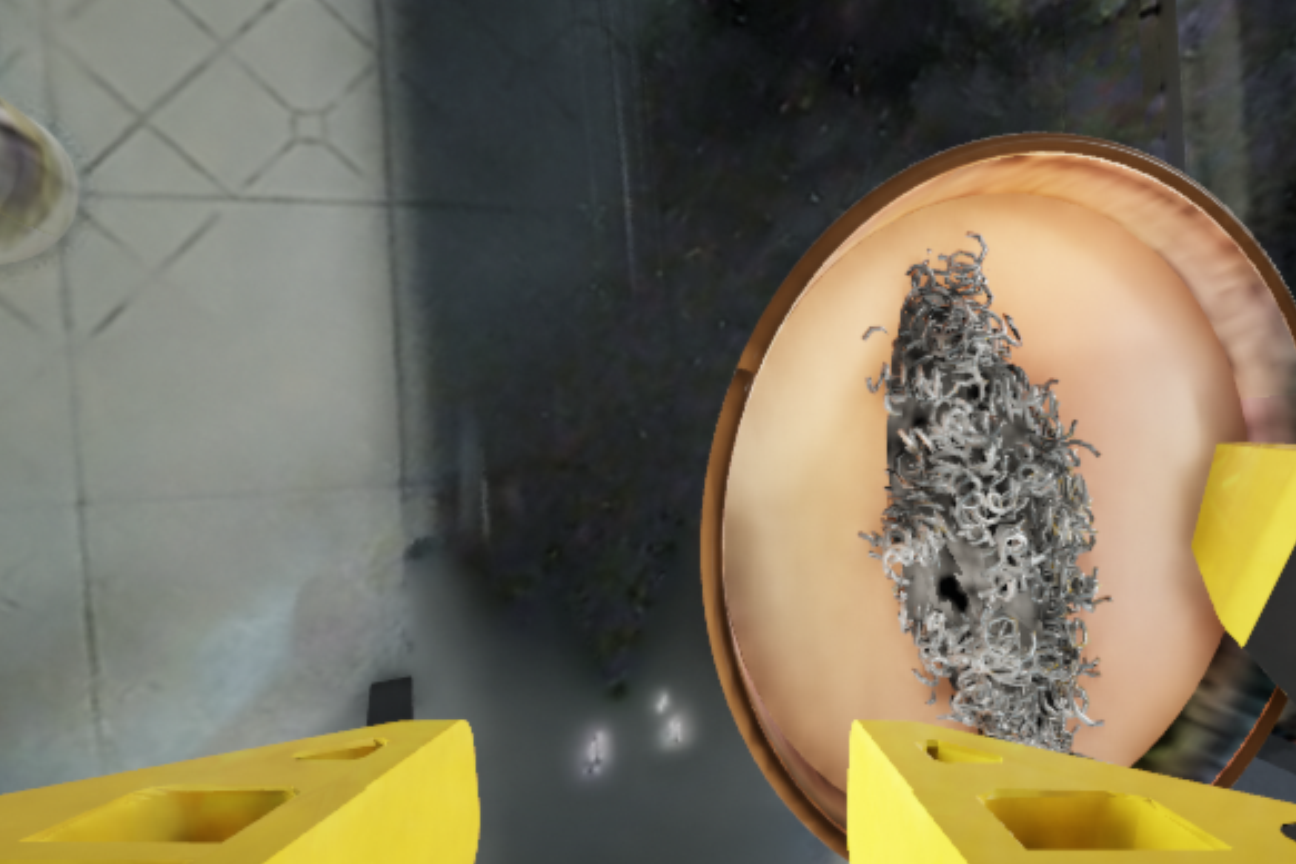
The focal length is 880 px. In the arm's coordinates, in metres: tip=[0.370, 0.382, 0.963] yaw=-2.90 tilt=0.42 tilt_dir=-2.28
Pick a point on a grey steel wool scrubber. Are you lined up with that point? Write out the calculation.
Grey steel wool scrubber: pixel (992, 571)
Where the gripper would land: (424, 416)
Offset right in the picture ≈ 0.064 m
Offset up in the picture ≈ 0.006 m (measured in the arm's xy plane; from this camera angle, the point appears below the landing spot)
Picture right, in the arm's axes = (cos(yaw), sin(yaw)) = (cos(-2.90), sin(-2.90)) = (-0.971, -0.239)
Picture up, in the arm's axes = (-sin(yaw), cos(yaw)) = (0.239, -0.971)
Move = offset right × picture right + offset up × picture up = 0.064 × (-0.971, -0.239) + 0.006 × (0.239, -0.971) = (-0.061, -0.021) m
Goal = tip + move = (0.370, 0.382) + (-0.061, -0.021) = (0.309, 0.361) m
Distance to move = √((-0.061)² + (-0.021)²) = 0.065 m
Lined up (within 0.02 m)? 0.065 ≥ 0.02, so no
